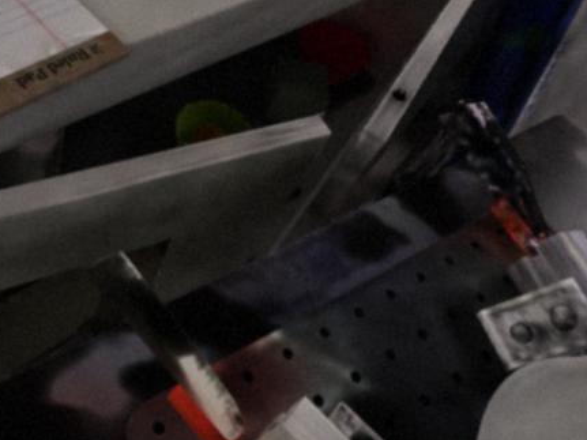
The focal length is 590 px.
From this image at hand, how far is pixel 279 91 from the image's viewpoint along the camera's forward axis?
0.82 m

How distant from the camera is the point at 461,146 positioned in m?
0.44

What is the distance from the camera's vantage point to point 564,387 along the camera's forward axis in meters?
0.27

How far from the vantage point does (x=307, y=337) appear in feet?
1.06

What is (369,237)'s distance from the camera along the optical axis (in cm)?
39.4

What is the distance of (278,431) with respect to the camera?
0.26 meters

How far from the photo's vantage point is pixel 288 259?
14.23 inches

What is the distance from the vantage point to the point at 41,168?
0.61 meters

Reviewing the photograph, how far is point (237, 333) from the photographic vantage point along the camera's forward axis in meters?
0.32
